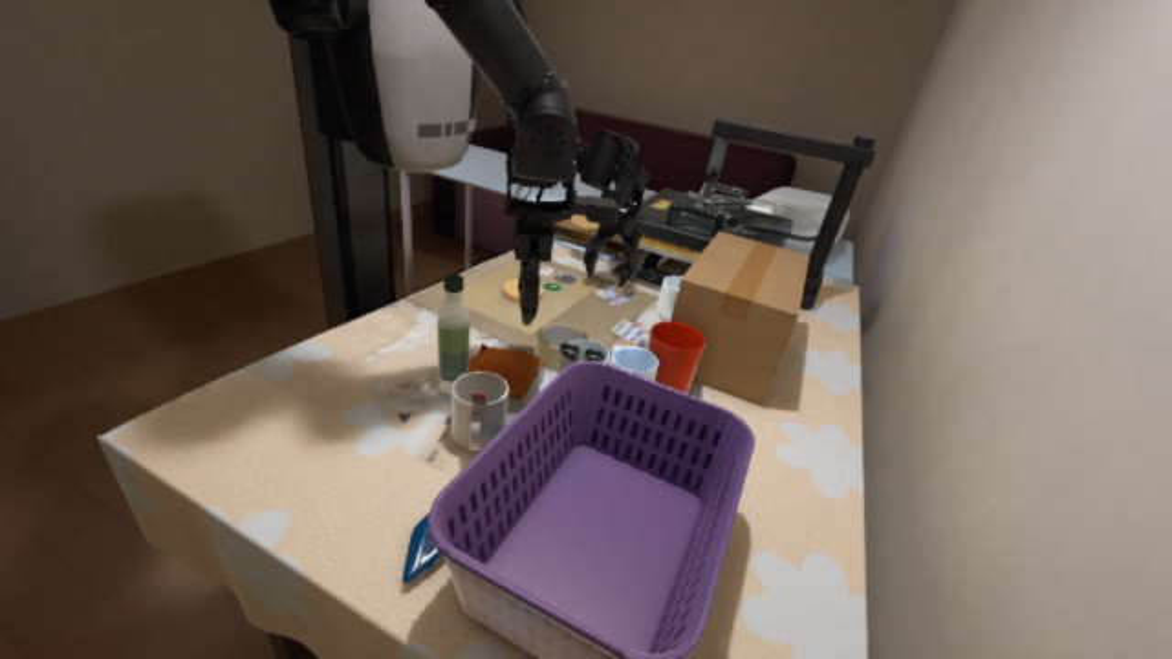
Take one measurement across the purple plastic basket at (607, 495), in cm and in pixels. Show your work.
True size ≈ 26.8 cm
Opposite edges: (454, 478), (724, 552)
Size in the image = √((724 − 454)² + (552 − 478)²) = 280 px
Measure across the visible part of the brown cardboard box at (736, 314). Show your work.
True size ≈ 19.7 cm
Opposite edges: (677, 295), (791, 332)
Size in the image = √((791 − 677)² + (332 − 295)²) = 120 px
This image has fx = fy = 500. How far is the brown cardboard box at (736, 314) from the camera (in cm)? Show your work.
Distance from the camera = focal length × true size ÷ size in the image = 500 × 19.7 ÷ 120 = 82.1 cm
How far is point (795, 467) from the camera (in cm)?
77.7
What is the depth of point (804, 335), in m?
1.171
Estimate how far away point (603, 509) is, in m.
0.652
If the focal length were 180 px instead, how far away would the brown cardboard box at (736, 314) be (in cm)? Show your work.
Distance from the camera = focal length × true size ÷ size in the image = 180 × 19.7 ÷ 120 = 29.6 cm
